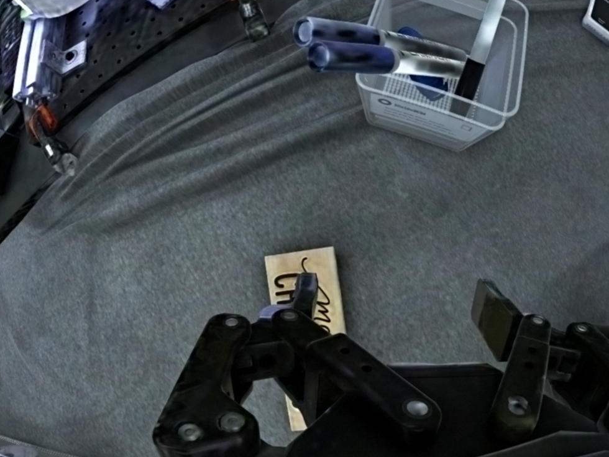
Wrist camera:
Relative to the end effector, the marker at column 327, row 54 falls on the left.
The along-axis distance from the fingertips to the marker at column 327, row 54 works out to 0.6in.
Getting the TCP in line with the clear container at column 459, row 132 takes 2.2in to the right and 2.9in up.
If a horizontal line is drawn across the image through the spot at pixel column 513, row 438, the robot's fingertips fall above it.
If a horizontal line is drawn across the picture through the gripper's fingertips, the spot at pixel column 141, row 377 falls below it.
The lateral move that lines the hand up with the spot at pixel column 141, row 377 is 8.0in to the left.
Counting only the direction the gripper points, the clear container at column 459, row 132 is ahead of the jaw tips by 3.6in.
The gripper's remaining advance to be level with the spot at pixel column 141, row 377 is 3.1in.
